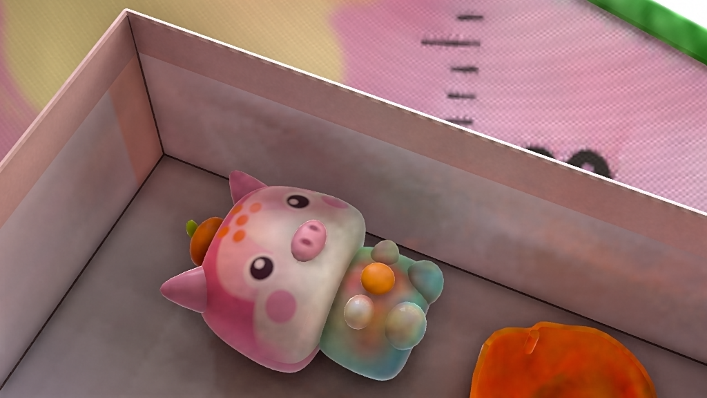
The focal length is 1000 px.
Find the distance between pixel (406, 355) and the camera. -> 10.3 inches.
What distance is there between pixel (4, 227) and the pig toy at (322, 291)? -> 3.2 inches.
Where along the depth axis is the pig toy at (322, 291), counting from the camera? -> 10.0 inches.
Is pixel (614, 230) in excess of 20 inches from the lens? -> Nope.
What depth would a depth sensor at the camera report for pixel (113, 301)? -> 11.7 inches.
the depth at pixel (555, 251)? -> 10.8 inches.
